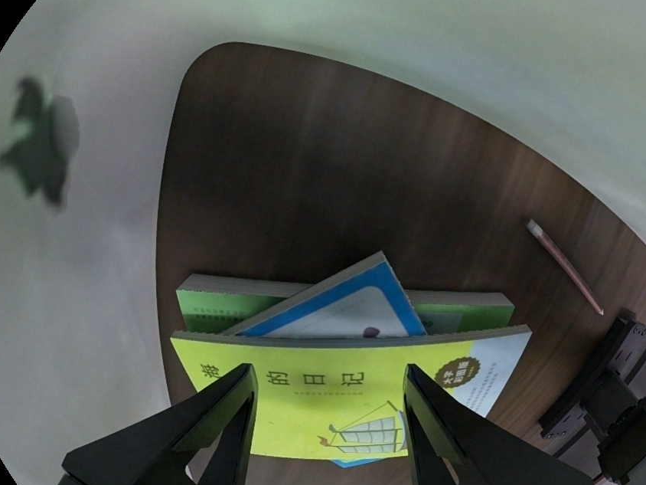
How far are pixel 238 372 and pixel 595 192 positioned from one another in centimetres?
28.1

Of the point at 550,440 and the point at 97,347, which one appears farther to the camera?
the point at 550,440

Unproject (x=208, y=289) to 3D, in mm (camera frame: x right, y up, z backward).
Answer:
(-74, -29, -167)

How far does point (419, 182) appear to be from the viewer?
15.7 centimetres

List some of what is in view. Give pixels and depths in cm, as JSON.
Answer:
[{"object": "blue book", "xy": [321, 312], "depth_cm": 14.5}, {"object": "pink pencil", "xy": [566, 265], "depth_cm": 15.9}]

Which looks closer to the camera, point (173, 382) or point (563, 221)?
point (563, 221)

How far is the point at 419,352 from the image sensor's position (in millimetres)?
142

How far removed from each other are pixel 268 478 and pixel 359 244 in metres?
0.382

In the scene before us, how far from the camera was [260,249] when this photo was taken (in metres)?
0.177

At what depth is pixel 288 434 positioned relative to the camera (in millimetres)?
188

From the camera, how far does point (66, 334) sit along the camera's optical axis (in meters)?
0.086

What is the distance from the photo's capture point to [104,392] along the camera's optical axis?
113 mm

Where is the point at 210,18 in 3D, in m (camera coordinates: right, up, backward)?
(-0.059, 0.112, -0.100)

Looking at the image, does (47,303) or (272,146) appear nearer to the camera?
(47,303)

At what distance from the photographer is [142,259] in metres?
0.167

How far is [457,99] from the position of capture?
0.455ft

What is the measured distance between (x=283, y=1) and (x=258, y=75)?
0.244 feet

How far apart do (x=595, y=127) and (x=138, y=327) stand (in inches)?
10.93
